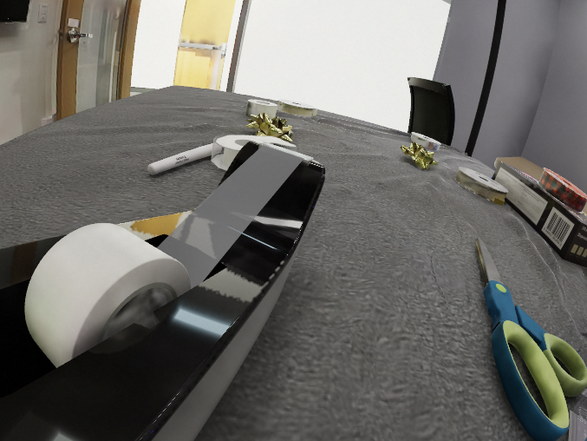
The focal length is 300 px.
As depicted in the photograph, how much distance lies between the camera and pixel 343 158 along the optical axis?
387 mm

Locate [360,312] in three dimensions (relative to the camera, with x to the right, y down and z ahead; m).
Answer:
(0.034, 0.046, 0.142)

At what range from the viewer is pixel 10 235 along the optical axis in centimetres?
12.3

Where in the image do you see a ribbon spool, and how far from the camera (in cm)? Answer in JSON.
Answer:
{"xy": [564, 187], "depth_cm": 31.5}

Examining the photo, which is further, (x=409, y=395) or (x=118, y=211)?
(x=118, y=211)

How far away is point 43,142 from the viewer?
0.794 feet

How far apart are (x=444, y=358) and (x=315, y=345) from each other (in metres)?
0.069

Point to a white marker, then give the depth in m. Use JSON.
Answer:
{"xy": [185, 156], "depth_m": 0.250}

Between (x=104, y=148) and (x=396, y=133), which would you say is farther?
(x=396, y=133)

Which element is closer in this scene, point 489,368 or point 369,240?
point 489,368

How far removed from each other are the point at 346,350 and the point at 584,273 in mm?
425

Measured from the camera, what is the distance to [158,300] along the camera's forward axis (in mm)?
63

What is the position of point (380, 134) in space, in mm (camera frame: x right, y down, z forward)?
(200, -197, 649)

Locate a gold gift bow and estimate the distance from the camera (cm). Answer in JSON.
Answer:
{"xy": [281, 128], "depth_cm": 39.8}

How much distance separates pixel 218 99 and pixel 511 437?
2.282ft

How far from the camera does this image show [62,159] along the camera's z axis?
0.217 m

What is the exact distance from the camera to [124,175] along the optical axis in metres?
0.216

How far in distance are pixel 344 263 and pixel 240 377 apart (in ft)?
0.323

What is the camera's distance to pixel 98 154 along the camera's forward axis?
0.242 m

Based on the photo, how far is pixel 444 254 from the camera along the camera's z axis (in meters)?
0.220
